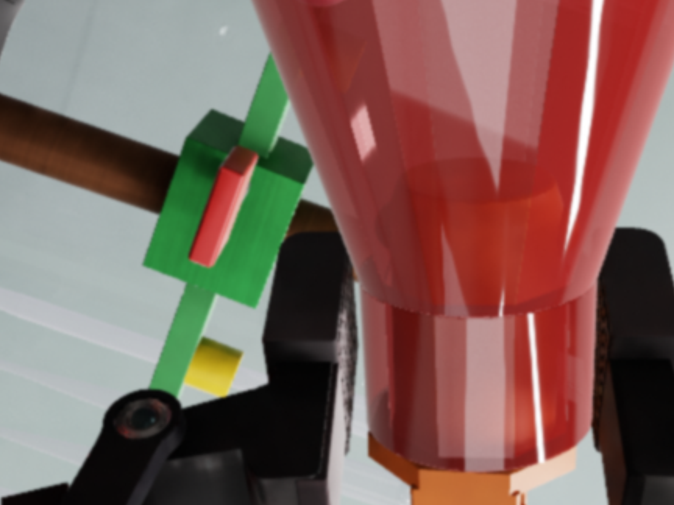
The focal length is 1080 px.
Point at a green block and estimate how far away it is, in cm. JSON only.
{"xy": [244, 214], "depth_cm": 26.3}
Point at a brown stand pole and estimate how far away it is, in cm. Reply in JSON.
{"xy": [3, 141], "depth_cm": 26.3}
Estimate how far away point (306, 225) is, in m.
0.272
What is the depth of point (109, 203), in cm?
78.3
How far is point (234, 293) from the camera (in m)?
0.271
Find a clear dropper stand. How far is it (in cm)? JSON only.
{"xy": [75, 278], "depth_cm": 36.0}
